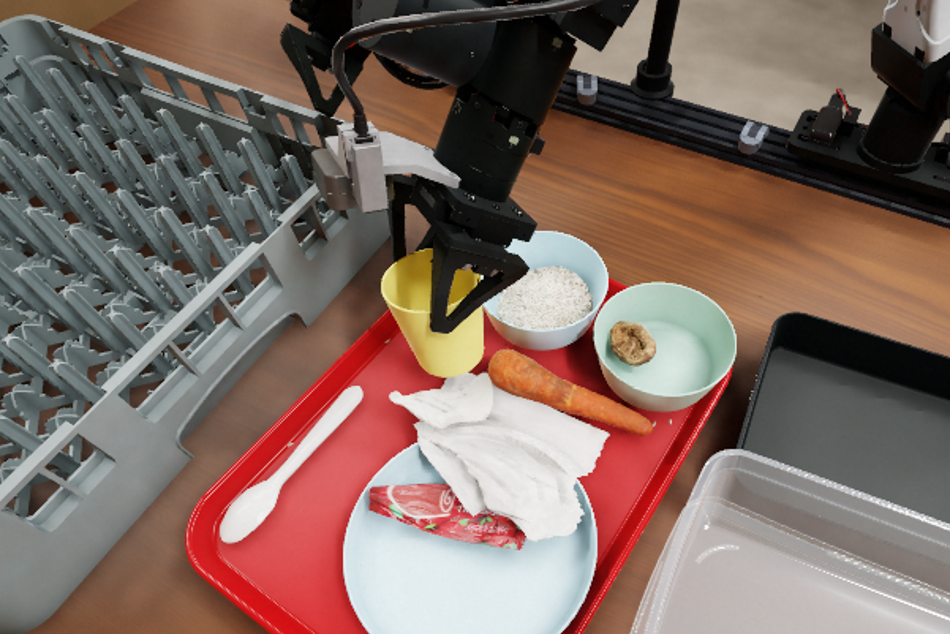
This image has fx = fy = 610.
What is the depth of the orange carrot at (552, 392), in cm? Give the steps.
True span ≈ 13.8 cm
Endpoints: (490, 361), (636, 434)
Span in the image = √((636 - 490)² + (434 - 361)²) = 163 px
Depth = focal length · true span / span in the image = 610 · 13.8 / 163 = 51.6 cm
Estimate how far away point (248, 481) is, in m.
0.494
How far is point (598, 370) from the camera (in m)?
0.550
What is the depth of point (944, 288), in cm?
60.4
